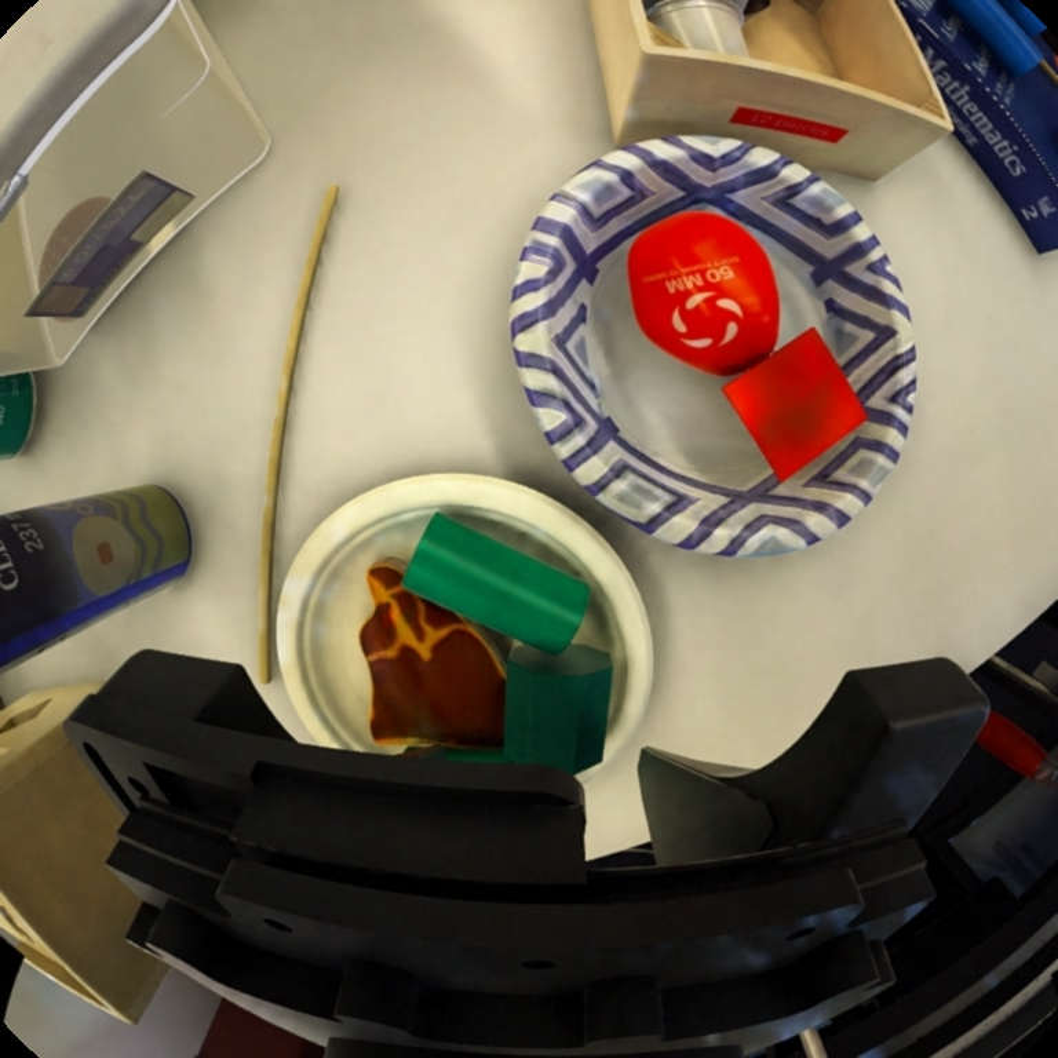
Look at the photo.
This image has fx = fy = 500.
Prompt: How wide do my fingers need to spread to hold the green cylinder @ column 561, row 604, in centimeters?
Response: 2.9

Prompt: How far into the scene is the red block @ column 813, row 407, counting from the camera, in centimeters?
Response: 14.1

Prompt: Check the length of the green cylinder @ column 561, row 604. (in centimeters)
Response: 5.9

